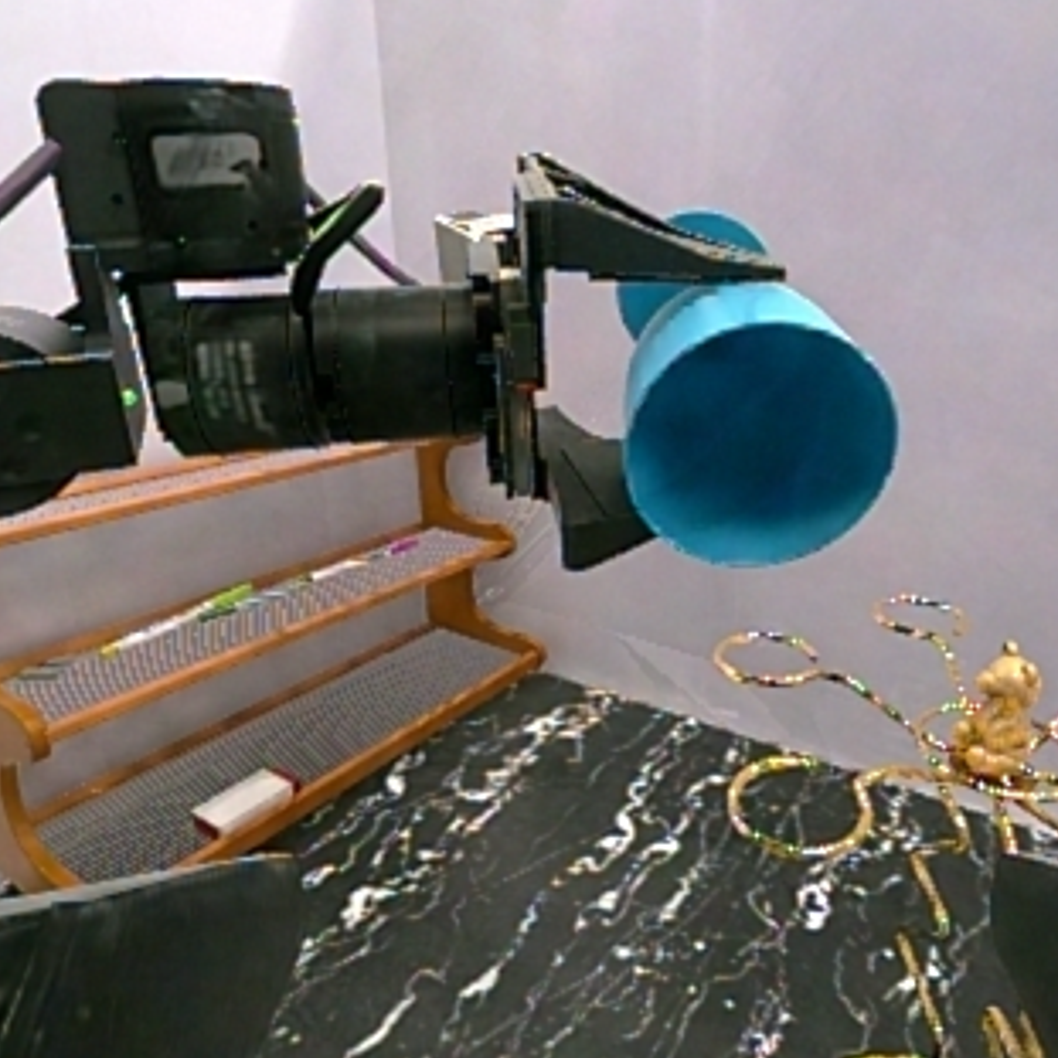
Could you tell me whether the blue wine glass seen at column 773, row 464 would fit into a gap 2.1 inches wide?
no

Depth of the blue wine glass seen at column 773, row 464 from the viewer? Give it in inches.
about 12.0 inches

